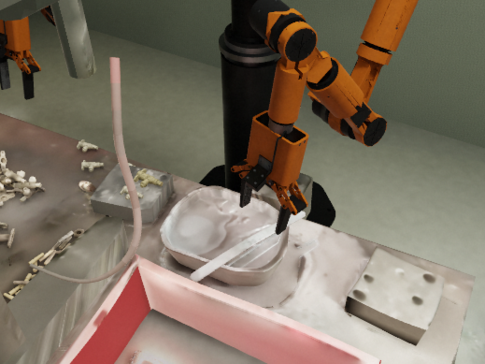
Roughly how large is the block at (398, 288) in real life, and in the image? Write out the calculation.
True size ≈ 13.5 cm
Endpoints: (379, 328), (411, 264)
Apparent size = √((411 - 379)² + (328 - 264)²) = 72 px
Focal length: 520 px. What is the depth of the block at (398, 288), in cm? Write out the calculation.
Depth = focal length × true size / apparent size = 520 × 13.5 / 72 = 97.5 cm
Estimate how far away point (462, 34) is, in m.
2.277
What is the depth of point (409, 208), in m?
2.245
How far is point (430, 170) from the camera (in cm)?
242.5
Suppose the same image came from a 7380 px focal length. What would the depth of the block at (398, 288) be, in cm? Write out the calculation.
Depth = focal length × true size / apparent size = 7380 × 13.5 / 72 = 1383.8 cm
